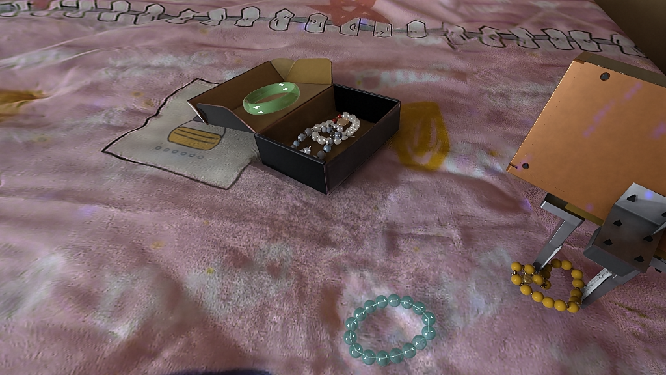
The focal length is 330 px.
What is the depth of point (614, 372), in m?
0.25
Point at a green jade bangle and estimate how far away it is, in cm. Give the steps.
Pixel: (270, 109)
Edges: (244, 107), (299, 89)
Span in the image = sqrt((299 - 244)^2 + (107 - 89)^2) = 58 px
Physical span: about 7.4 cm
Depth = focal length * physical span / span in the image = 330 * 7.4 / 58 = 42.1 cm
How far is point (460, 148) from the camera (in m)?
0.41
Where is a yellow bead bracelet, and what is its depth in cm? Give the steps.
Pixel: (574, 300)
Edges: (511, 278), (582, 288)
Span in the image = sqrt((582 - 511)^2 + (288 - 278)^2) = 72 px
Physical span: about 5.8 cm
Depth = focal length * physical span / span in the image = 330 * 5.8 / 72 = 26.6 cm
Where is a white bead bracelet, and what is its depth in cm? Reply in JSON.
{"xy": [350, 131], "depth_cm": 41.2}
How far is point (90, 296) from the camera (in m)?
0.28
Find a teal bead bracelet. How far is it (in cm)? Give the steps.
Pixel: (393, 355)
Edges: (350, 345), (431, 312)
Span in the image = sqrt((431 - 350)^2 + (345 - 312)^2) = 87 px
Physical span: about 7.2 cm
Depth = focal length * physical span / span in the image = 330 * 7.2 / 87 = 27.3 cm
